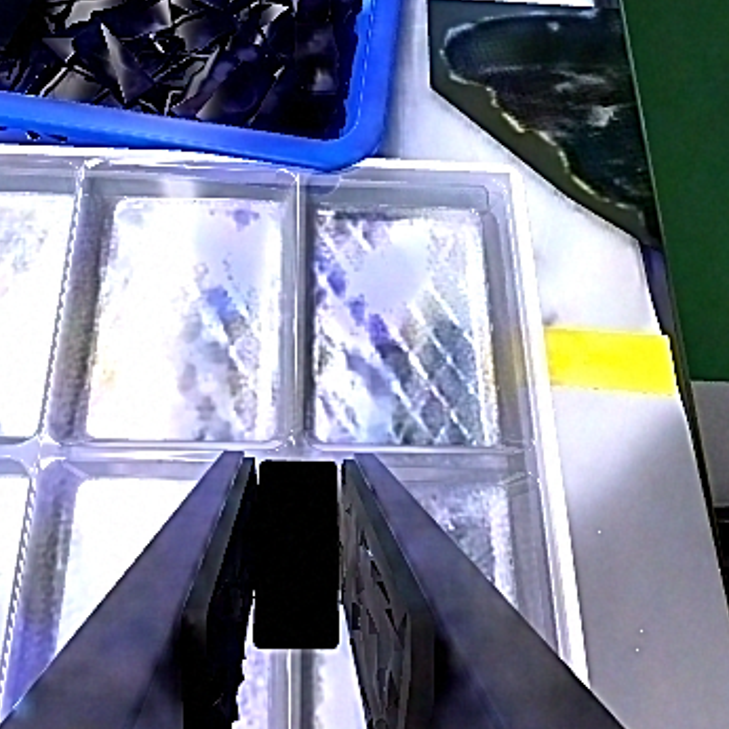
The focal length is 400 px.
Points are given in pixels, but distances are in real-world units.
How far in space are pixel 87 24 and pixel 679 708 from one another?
1.057ft

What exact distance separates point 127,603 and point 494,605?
0.029 meters

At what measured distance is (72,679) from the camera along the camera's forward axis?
0.72 inches

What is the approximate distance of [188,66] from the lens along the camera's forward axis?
0.559 ft

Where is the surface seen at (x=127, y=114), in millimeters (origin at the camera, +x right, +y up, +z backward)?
(-84, 78, -138)

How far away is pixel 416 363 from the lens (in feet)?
0.457

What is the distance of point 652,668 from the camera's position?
0.433 feet

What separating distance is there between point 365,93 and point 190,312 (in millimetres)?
98

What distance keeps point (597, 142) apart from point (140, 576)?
0.239m

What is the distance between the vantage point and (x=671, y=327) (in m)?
0.187

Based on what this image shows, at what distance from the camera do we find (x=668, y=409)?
0.562 feet

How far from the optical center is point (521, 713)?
0.85 inches

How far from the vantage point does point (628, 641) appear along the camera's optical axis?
13.4 centimetres

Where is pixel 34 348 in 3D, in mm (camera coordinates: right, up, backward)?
(-108, 2, -113)

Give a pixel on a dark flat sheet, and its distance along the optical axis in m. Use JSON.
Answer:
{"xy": [593, 144], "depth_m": 0.213}
